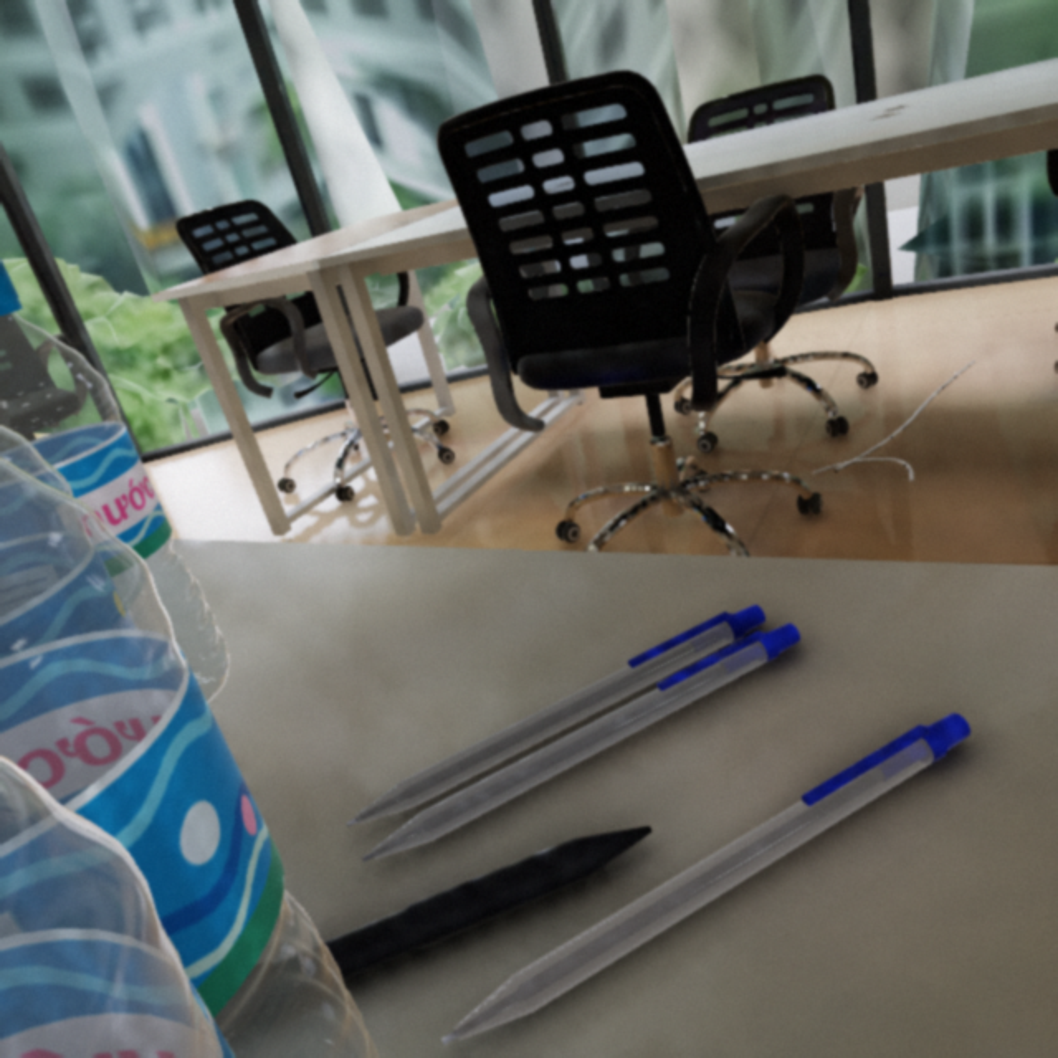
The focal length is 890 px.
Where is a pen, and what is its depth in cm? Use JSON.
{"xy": [637, 926], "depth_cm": 18.5}
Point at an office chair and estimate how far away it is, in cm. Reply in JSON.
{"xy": [584, 190], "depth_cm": 147.7}
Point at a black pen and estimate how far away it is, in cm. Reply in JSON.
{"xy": [475, 895], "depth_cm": 20.1}
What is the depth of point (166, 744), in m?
0.116
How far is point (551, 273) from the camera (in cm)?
162.1
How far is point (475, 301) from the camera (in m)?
1.726
